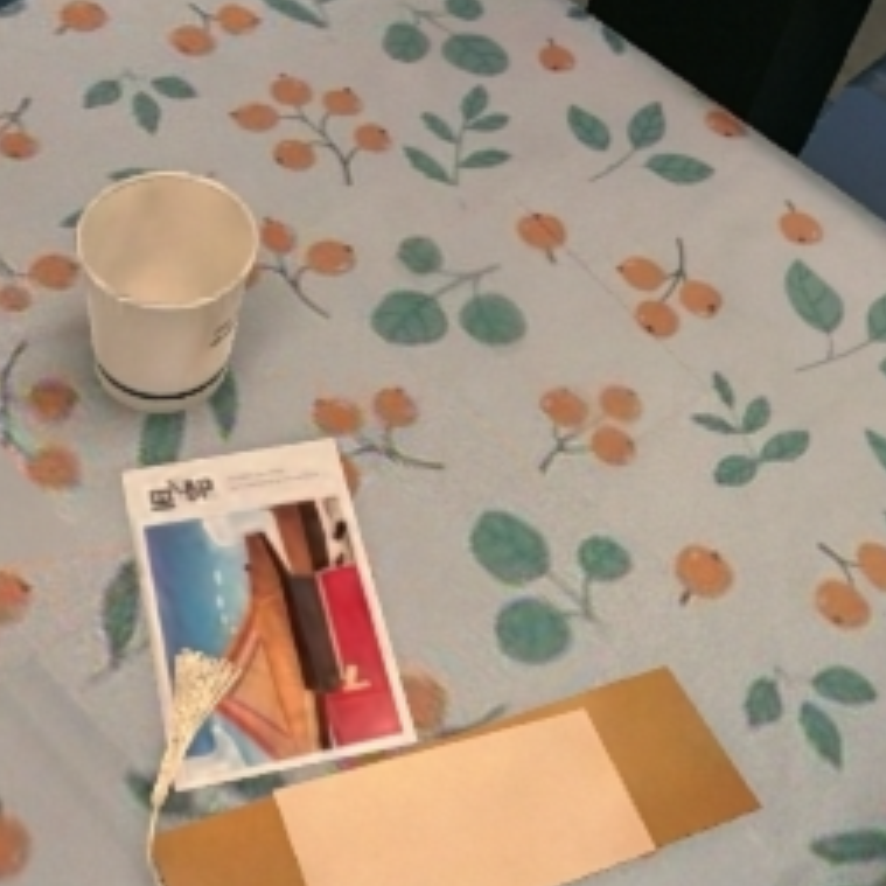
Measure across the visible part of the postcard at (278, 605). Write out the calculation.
Real size ≈ 9.2 cm
Opposite edges: (147, 632), (374, 586)
Size in the image = √((374 − 147)² + (632 − 586)²) = 232 px
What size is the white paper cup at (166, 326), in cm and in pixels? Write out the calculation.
Real size ≈ 10.3 cm
Opposite edges: (166, 171), (166, 413)
Size in the image = 413 − 171 = 242 px
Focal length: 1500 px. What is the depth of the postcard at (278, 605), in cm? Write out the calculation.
Distance = focal length × real size ÷ size in the image = 1500 × 9.2 ÷ 232 = 59.5 cm
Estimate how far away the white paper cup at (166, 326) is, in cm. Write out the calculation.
Distance = focal length × real size ÷ size in the image = 1500 × 10.3 ÷ 242 = 63.8 cm
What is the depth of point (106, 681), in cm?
57.1
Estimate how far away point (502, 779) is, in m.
0.56
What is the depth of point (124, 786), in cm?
54.7
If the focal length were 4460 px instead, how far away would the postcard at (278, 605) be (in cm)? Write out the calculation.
Distance = focal length × real size ÷ size in the image = 4460 × 9.2 ÷ 232 = 176.9 cm
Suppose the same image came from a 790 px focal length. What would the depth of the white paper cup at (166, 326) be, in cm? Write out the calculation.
Distance = focal length × real size ÷ size in the image = 790 × 10.3 ÷ 242 = 33.6 cm
